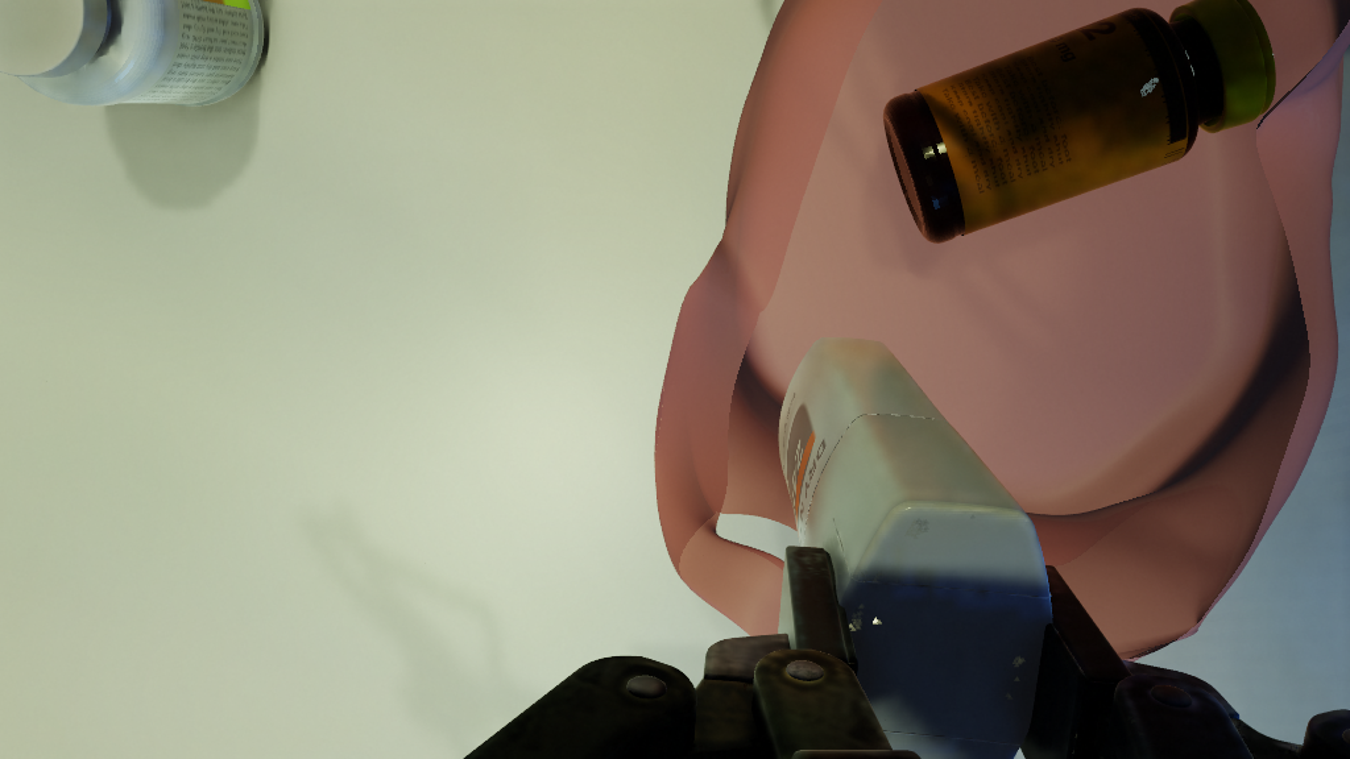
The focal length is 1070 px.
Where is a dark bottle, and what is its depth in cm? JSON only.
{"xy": [1035, 102], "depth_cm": 31.2}
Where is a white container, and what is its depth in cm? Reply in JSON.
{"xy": [862, 381], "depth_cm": 20.6}
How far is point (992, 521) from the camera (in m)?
0.14
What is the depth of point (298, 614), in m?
0.43
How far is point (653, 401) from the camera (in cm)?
39.5
